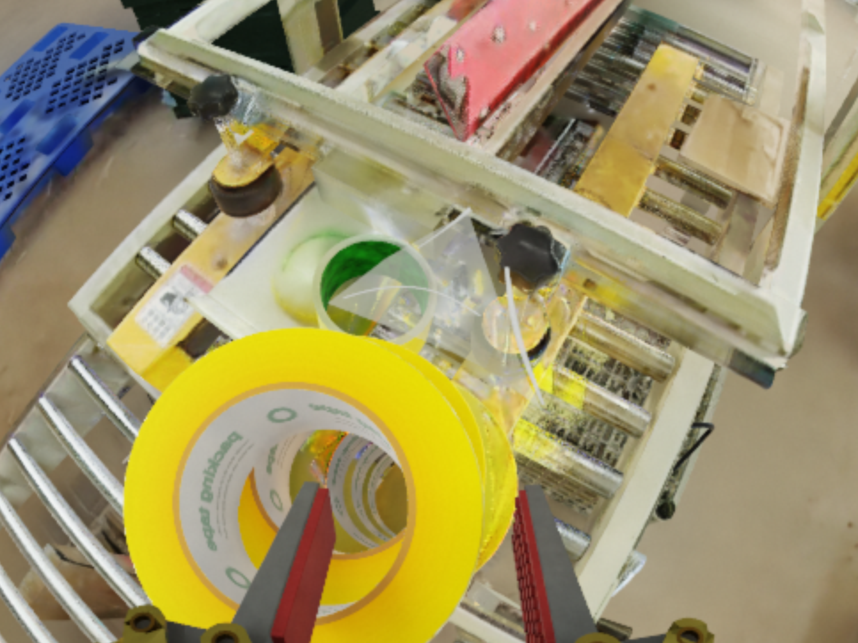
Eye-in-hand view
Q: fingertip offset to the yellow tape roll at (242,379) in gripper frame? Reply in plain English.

You'd move 2.4 inches to the left, 1.2 inches up and 1.1 inches forward.

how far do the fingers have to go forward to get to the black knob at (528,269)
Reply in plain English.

About 6.8 inches.

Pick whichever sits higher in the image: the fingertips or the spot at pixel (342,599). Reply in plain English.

The fingertips are higher in the image.

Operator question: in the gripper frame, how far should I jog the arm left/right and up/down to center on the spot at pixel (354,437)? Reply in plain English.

In gripper coordinates, pointing the fingers straight at the spot at pixel (354,437) calls for a shift of 1.8 inches to the left and 2.1 inches down.

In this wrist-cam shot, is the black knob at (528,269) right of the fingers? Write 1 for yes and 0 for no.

1

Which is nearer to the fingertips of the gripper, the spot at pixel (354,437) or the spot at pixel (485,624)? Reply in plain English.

The spot at pixel (354,437) is nearer.

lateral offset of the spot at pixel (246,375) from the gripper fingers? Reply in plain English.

2.4 inches to the left.

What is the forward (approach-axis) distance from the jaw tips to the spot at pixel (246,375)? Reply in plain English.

About 1.1 inches, forward only.

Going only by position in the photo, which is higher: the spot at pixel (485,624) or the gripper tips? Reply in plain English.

The gripper tips are higher in the photo.

